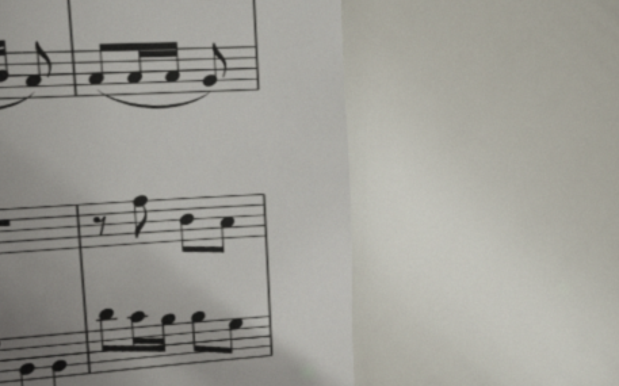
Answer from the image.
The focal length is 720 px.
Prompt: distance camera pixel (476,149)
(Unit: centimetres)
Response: 12.8 centimetres.

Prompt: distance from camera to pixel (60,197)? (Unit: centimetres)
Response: 11.6 centimetres.

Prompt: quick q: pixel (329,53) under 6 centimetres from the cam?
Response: No.

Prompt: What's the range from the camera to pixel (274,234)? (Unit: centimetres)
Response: 12.0 centimetres.

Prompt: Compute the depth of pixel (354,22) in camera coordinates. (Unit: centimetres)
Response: 12.2 centimetres.

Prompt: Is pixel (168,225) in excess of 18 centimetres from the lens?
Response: No.

